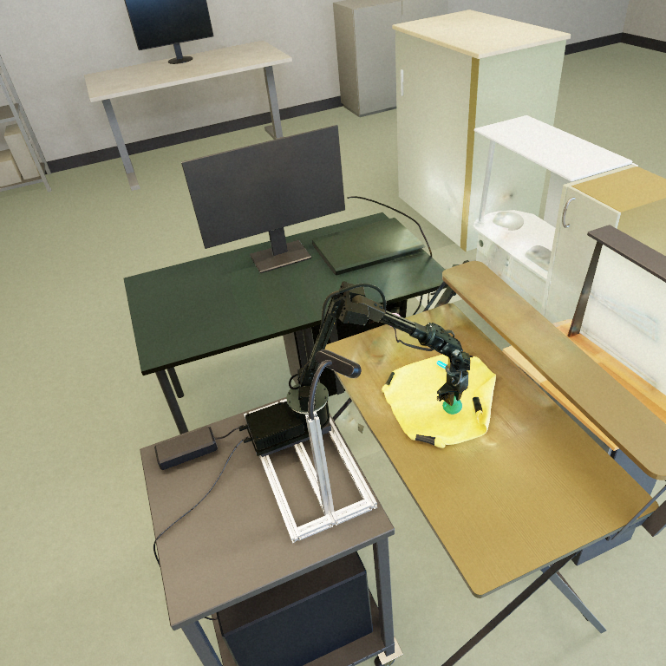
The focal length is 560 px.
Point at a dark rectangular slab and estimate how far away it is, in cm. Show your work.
Pixel: (382, 245)
Edge pixels: (321, 257), (411, 233)
Apparent span = √((411 − 321)² + (257 − 233)²) = 93 px
Actual span ≈ 37.2 cm
Depth = focal length × actual span ÷ apparent span = 560 × 37.2 ÷ 93 = 224.0 cm
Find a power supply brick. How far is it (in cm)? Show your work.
Pixel: (190, 441)
Edge pixels: (157, 458), (214, 438)
Apparent span = √((214 − 157)² + (458 − 438)²) = 60 px
Actual span ≈ 13.8 cm
Depth = focal length × actual span ÷ apparent span = 560 × 13.8 ÷ 60 = 128.8 cm
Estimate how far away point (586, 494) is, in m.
1.19
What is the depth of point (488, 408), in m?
1.38
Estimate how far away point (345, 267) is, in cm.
206.1
